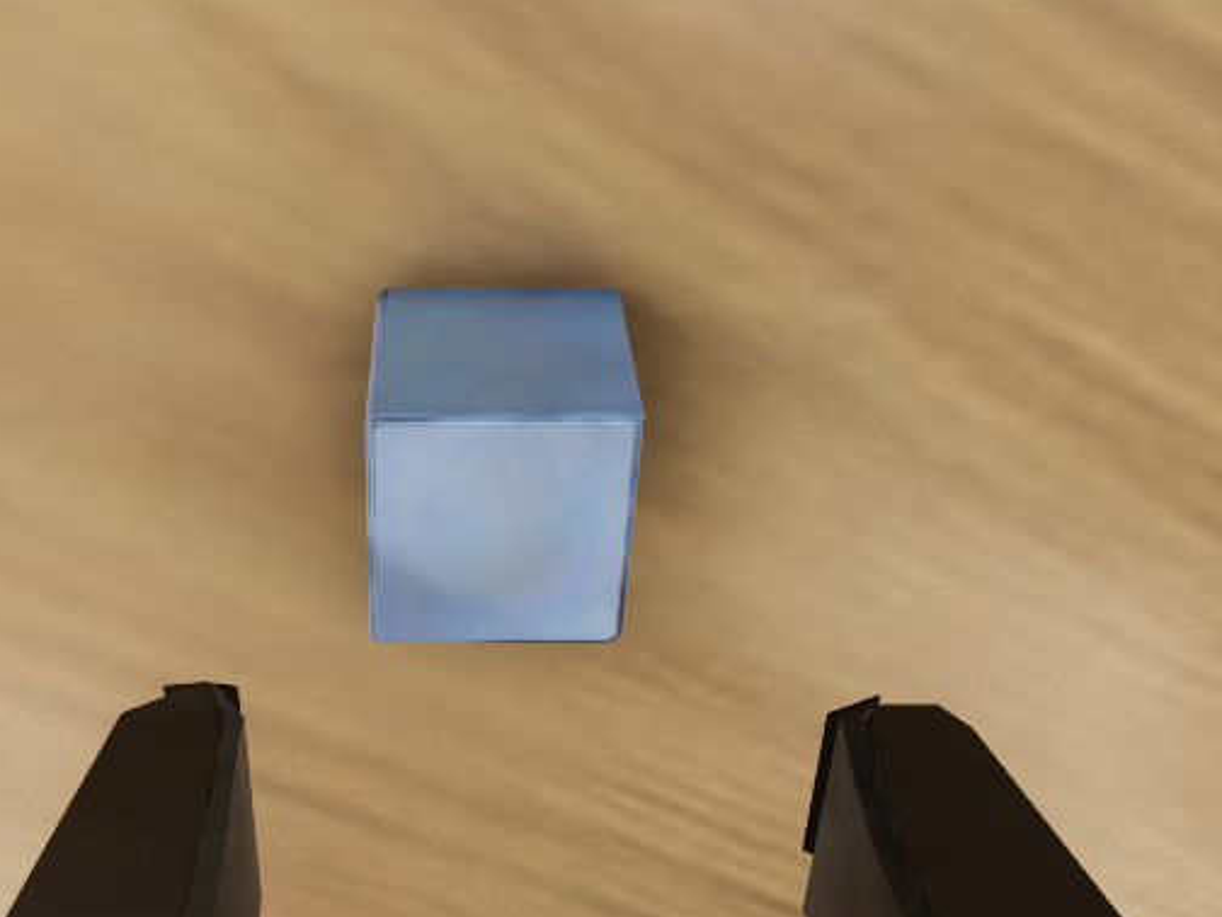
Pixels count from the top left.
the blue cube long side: 4.0 cm.
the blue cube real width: 2.8 cm.
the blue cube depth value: 15.6 cm.
